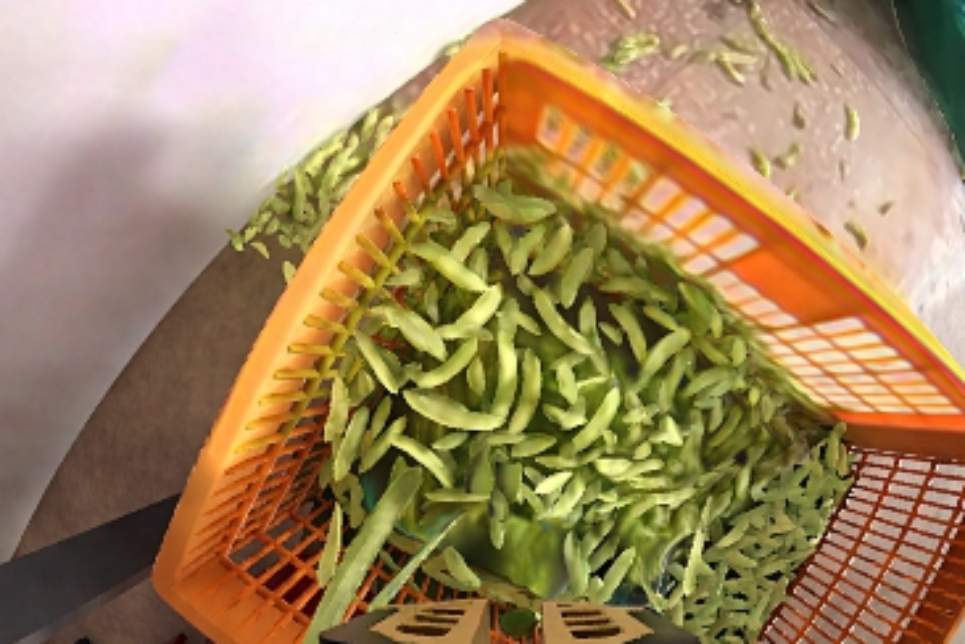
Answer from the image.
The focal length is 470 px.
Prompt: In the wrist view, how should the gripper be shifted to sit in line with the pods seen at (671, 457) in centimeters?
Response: In the wrist camera view, aligning the jaws with the pods seen at (671, 457) takes a move of 11.3 cm right and 0.4 cm up.

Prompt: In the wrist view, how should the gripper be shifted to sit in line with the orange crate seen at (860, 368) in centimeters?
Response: In the wrist camera view, aligning the jaws with the orange crate seen at (860, 368) takes a move of 24.5 cm right and 6.5 cm up.

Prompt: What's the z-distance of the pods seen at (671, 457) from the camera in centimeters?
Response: The distance between the lens and the pods seen at (671, 457) is 32.5 cm.

